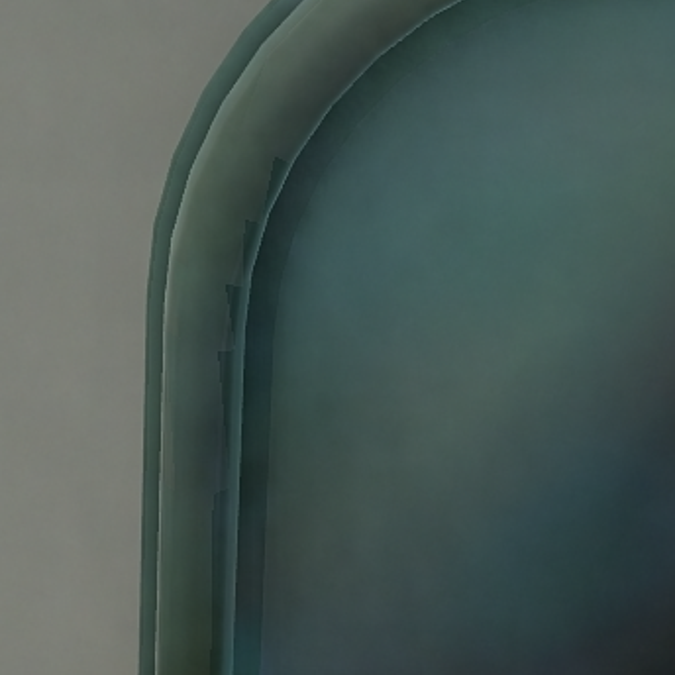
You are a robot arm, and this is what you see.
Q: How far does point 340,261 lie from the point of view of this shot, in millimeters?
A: Its depth is about 89 millimeters.
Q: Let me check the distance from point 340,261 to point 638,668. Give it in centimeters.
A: Looks like 3.4 centimeters.
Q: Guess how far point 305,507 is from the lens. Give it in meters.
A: It's about 0.093 meters away.
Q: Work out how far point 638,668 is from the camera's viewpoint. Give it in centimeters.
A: Roughly 9.8 centimeters.
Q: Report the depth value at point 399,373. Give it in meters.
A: Roughly 0.091 meters.
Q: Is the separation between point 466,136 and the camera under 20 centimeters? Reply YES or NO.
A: YES
